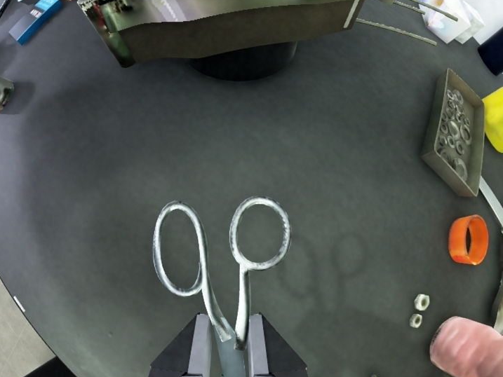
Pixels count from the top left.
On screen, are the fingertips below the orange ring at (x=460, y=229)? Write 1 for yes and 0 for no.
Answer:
1
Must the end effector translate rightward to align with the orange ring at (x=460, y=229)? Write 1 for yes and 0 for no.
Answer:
1
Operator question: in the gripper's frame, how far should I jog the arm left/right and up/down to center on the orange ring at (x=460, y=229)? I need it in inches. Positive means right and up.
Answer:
(8.9, 1.1)
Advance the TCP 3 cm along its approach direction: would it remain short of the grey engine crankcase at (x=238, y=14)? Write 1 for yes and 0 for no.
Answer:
1
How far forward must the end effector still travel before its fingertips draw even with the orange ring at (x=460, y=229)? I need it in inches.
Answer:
2.6
